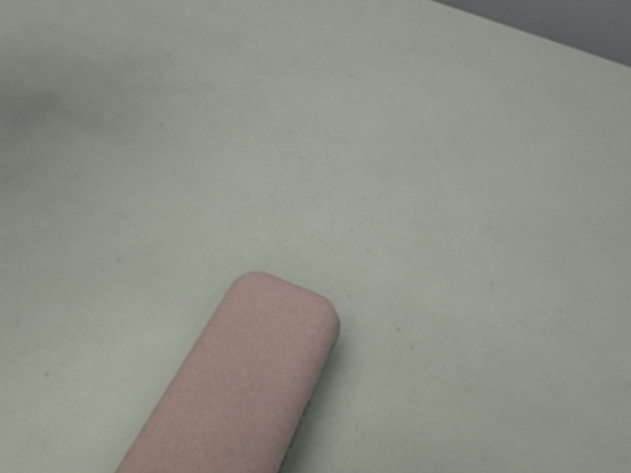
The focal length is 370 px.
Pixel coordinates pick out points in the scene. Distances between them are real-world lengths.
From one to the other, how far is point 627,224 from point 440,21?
0.33m

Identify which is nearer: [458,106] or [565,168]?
[565,168]

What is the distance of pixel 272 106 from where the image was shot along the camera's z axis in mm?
390

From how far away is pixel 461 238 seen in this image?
31.0cm

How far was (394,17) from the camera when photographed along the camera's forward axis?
507mm

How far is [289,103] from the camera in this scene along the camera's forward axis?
15.54 inches

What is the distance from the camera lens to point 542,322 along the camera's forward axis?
0.27 metres

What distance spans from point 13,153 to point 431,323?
36.6 centimetres

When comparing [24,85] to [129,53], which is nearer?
[24,85]

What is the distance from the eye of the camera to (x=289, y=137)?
36.6cm

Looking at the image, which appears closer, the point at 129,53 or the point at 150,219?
the point at 150,219

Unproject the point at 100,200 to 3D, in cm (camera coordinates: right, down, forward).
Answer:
(-16.9, -2.3, 30.7)

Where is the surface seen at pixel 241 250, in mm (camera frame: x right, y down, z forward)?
(-56, 15, 288)

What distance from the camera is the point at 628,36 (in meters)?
0.48

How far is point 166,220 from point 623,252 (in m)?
0.38

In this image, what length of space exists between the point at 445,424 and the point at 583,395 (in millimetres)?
103

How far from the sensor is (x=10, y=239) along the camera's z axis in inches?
11.04
